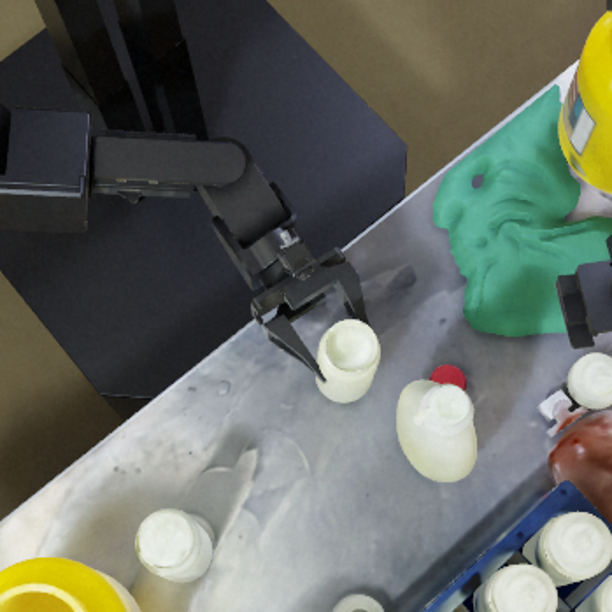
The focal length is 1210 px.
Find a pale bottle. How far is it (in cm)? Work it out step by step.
Pixel: (344, 339)
Edges: (317, 351), (375, 370)
Apparent size = sqrt((375 - 317)^2 + (370 - 351)^2) = 61 px
Physical size: about 5.6 cm
Depth = focal length * physical size / apparent size = 1210 * 5.6 / 61 = 111.1 cm
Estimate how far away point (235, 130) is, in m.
1.90
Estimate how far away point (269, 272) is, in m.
1.18
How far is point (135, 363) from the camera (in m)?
1.80
